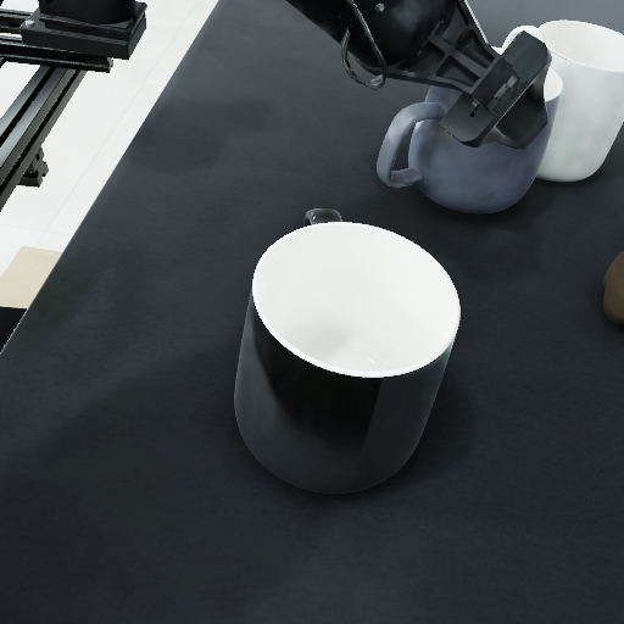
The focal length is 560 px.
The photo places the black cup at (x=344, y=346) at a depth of 0.303 meters.
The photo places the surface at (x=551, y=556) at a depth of 0.247 meters.
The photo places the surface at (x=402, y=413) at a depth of 0.214 meters.
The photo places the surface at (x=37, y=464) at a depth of 0.250 meters.
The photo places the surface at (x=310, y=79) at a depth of 0.514 meters.
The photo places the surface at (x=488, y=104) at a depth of 0.261 meters.
